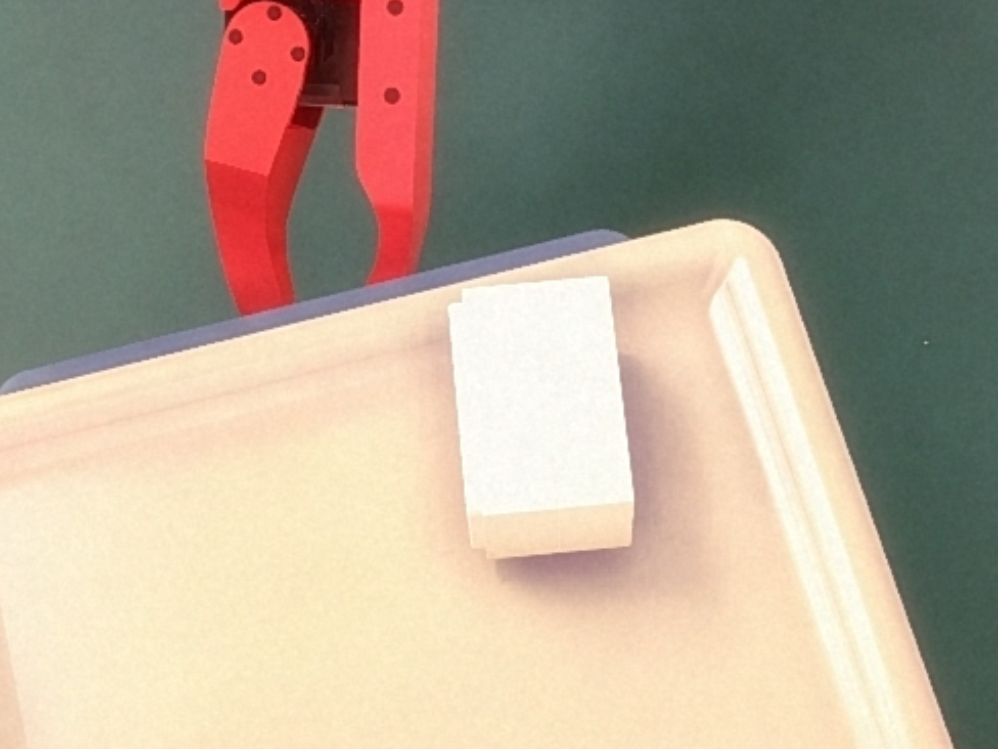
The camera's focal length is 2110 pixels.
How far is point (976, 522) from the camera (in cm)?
45.6
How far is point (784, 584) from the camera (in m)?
0.275
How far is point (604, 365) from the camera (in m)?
0.266
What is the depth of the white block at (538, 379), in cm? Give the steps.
True size ≈ 3.4 cm
Edge pixels: (529, 282), (554, 552)
Apparent size = √((554 − 529)² + (552 − 282)²) = 271 px
Distance from the camera = focal length × true size ÷ apparent size = 2110 × 3.4 ÷ 271 = 26.5 cm
